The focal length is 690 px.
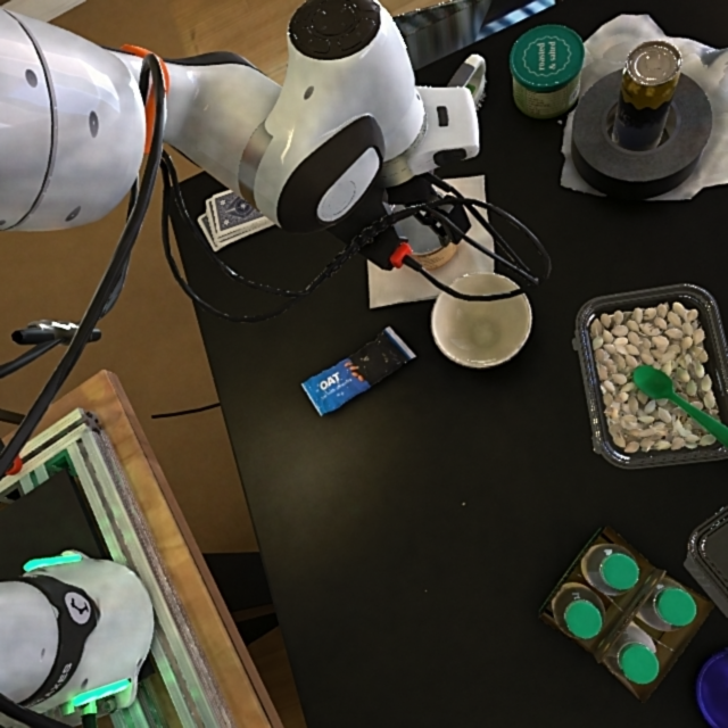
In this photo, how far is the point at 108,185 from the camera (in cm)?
36.8

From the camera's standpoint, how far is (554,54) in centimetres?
83.9

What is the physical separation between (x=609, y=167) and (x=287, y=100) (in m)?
0.45

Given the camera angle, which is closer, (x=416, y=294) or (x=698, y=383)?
(x=698, y=383)

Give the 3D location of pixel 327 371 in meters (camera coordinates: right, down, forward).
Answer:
(-0.046, 0.009, 0.859)

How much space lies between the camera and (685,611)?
0.57 metres

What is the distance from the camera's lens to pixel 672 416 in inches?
28.68

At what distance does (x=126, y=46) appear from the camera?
0.50 m

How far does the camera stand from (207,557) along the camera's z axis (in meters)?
0.95

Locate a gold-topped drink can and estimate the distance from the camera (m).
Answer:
(651, 98), 0.733 m

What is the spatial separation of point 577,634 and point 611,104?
606 mm

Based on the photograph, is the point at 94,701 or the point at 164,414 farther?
the point at 164,414

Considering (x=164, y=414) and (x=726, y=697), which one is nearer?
(x=726, y=697)

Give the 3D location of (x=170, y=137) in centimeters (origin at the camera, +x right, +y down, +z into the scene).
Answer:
(-15.7, -18.3, 55.3)

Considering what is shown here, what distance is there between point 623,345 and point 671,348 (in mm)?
48

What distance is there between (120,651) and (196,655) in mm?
88

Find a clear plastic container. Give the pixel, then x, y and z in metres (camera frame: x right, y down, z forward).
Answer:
(603, 436), at (0.252, 0.076, 0.721)

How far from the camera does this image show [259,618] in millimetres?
1446

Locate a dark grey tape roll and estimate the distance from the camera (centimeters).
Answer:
(601, 98), 83.0 centimeters

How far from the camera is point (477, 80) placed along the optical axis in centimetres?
90.3
